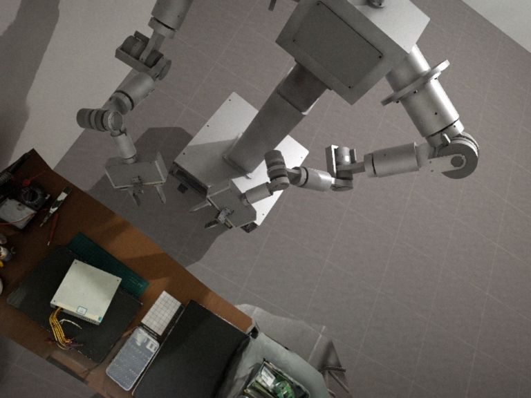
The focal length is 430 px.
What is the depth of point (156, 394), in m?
1.37
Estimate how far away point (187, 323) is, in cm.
147.7
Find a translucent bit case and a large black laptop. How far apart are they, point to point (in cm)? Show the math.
Translucent bit case: at (144, 343), depth: about 140.0 cm
Large black laptop: at (204, 354), depth: about 146.4 cm
Offset in the image plane: about 19.7 cm
Depth offset = 146.4 - 140.0 = 6.4 cm
Distance = sqrt(offset in the image plane^2 + depth offset^2) = sqrt(19.7^2 + 6.4^2) = 20.7 cm
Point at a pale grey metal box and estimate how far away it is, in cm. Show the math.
Position in the image: (87, 295)
Opposite edges: (62, 281), (111, 301)
Size in the image = sqrt((111 - 62)^2 + (301 - 281)^2) = 53 px
Actual size: about 15.6 cm
Depth = focal length * actual size / size in the image = 430 * 15.6 / 53 = 126.6 cm
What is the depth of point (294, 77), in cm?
146.1
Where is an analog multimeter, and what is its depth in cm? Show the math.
Position in the image: (18, 204)
Opposite edges: (11, 194), (35, 217)
Size in the image = sqrt((35 - 11)^2 + (217 - 194)^2) = 33 px
Actual size: about 10.7 cm
Depth = focal length * actual size / size in the image = 430 * 10.7 / 33 = 139.4 cm
